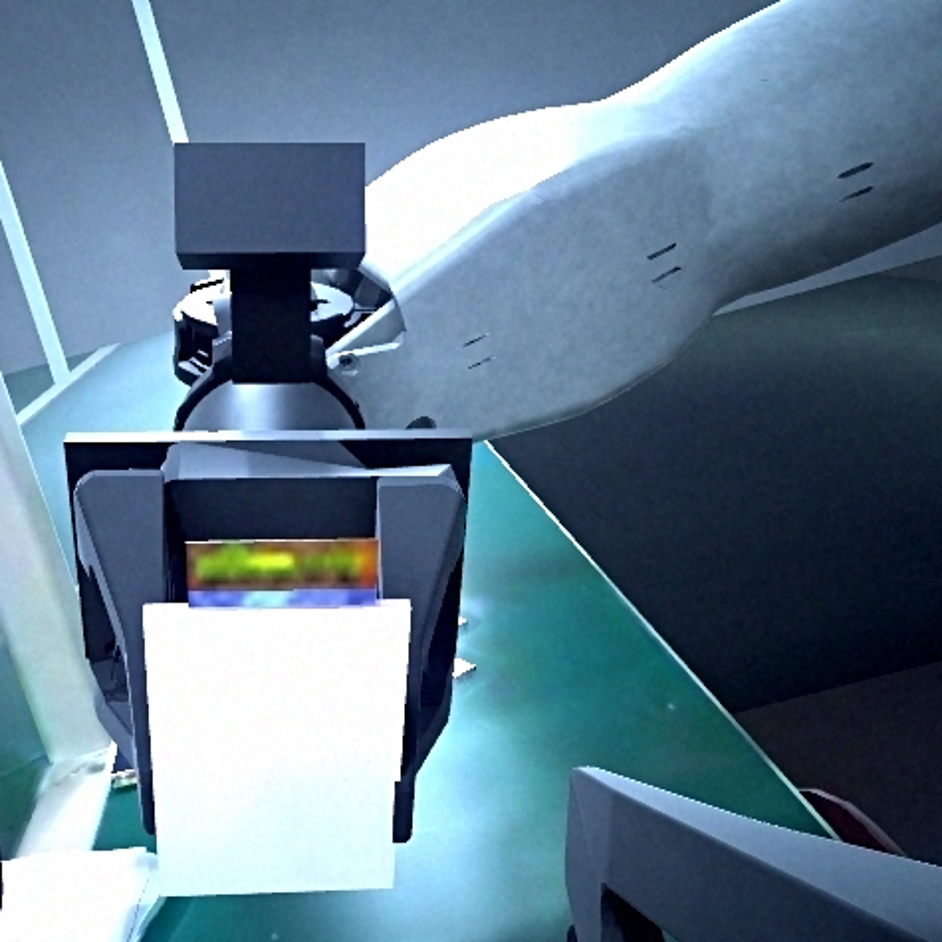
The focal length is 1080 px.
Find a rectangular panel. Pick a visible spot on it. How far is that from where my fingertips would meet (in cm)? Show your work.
Where the fingertips would meet: at (283, 831), depth ≈ 12.2 cm
Rectangular panel: at (238, 671), depth ≈ 18.3 cm
Forward = object depth - fingertip depth = 18.3 - 12.2 = 6.1 cm
Right of the fingertips ≈ -0.9 cm
Down from the fingertips ≈ -0.7 cm
Distance = √(forward² + right² + down²) = √(6.1² + (-0.9)² + (-0.7)²) = 6.2 cm
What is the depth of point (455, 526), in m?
0.239
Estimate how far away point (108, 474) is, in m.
0.243
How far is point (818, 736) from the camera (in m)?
1.737
